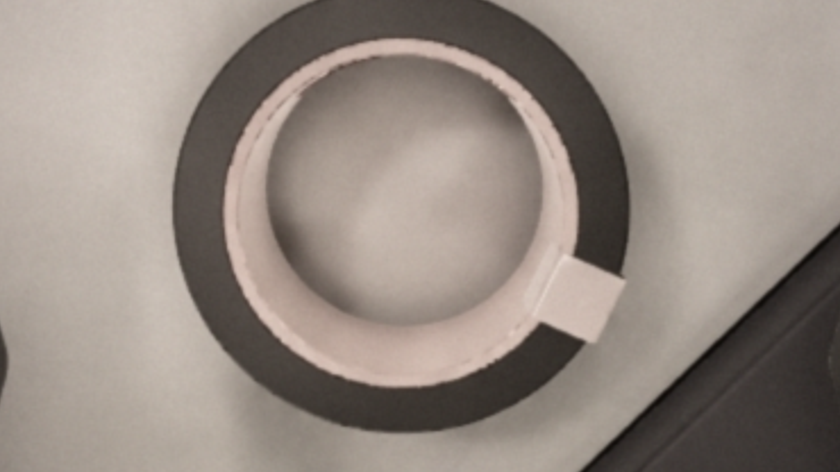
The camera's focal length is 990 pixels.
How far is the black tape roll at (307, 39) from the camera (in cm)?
11.7
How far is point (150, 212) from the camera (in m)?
0.137
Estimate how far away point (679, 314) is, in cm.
13.9
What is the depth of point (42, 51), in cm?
13.3
